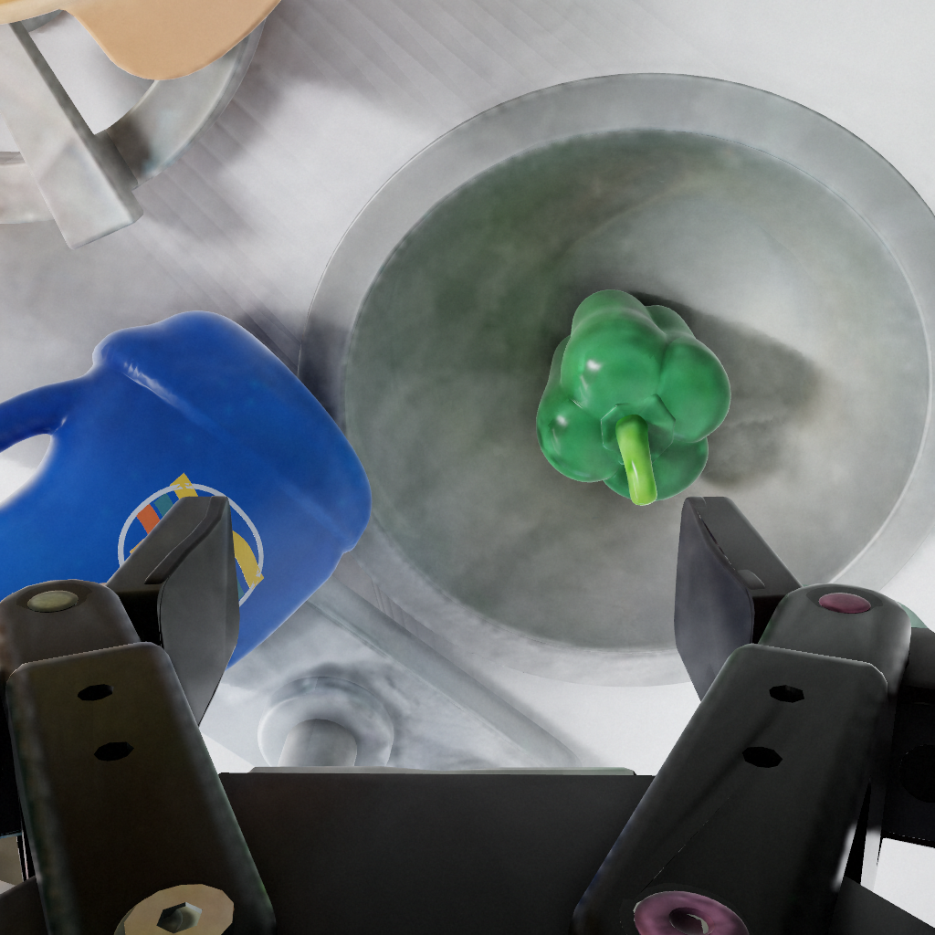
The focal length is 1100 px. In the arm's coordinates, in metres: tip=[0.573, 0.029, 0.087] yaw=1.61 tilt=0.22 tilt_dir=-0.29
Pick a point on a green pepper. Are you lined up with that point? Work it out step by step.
Green pepper: at (661, 412)
Where the gripper would land: (503, 236)
Error right in the image ≈ 0.042 m
Error up in the image ≈ -0.031 m
Image right, in the arm's axes = (cos(yaw), sin(yaw)) = (cos(1.61), sin(1.61)) = (-0.039, 0.999)
Image up, in the arm's axes = (-sin(yaw), cos(yaw)) = (-0.999, -0.039)
Move = error right · image right + error up · image up = 0.042 · (-0.039, 0.999) + (-0.031) · (-0.999, -0.039) = (0.029, 0.043) m
New position = tip + move = (0.573, 0.029) + (0.029, 0.043) = (0.602, 0.072) m
Distance to move = √(0.029² + 0.043²) = 0.052 m
Lined up (within 0.02 m)? 0.052 ≥ 0.02, so no
